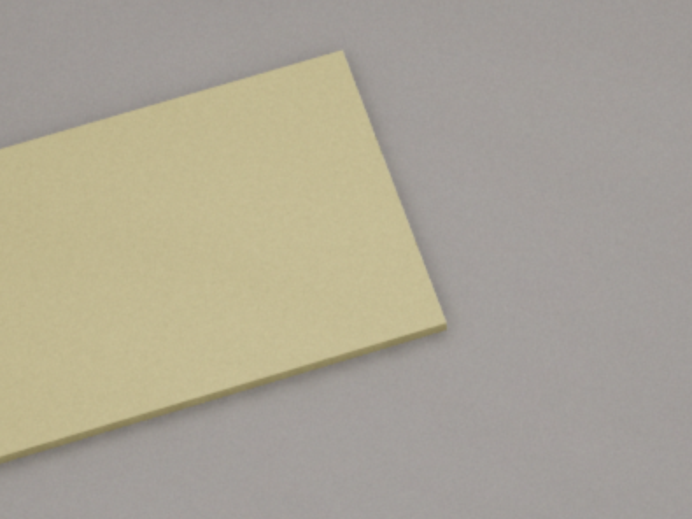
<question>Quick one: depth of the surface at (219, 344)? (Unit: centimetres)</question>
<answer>79.9 centimetres</answer>
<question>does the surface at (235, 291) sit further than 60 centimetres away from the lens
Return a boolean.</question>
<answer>true</answer>
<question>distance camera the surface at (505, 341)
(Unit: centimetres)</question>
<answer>78.5 centimetres</answer>
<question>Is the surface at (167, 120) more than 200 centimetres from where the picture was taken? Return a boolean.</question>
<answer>false</answer>
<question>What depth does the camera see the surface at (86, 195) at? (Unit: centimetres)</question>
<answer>87.3 centimetres</answer>
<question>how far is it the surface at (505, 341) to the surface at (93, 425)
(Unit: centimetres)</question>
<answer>21.5 centimetres</answer>
